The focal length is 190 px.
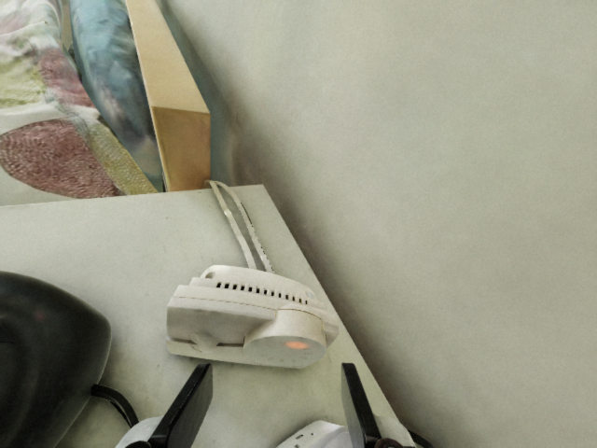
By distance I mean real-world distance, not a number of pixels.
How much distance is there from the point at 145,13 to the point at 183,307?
0.511 m

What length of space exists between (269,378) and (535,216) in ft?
0.687

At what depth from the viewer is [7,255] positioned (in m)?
0.148

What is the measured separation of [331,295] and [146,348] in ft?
0.718

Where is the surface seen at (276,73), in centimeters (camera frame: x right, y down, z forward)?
(-3.4, -23.1, 29.9)

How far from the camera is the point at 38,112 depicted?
0.863 feet

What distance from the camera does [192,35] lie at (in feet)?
2.183

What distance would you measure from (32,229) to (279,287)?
8.45 inches

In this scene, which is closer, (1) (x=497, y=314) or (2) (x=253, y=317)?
(2) (x=253, y=317)

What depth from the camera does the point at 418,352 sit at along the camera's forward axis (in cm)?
19.1

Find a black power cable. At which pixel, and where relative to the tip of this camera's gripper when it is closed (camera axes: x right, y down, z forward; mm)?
(102, 391), offset (-98, 9, -7)

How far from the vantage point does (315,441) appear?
4.48 inches

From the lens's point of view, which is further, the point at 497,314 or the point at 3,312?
the point at 497,314

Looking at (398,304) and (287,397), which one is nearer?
(287,397)

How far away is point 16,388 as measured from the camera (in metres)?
0.085

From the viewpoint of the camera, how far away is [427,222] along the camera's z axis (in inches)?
6.34

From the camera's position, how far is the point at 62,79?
0.933ft

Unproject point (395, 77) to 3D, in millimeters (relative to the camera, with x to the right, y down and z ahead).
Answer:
(80, -120, 160)
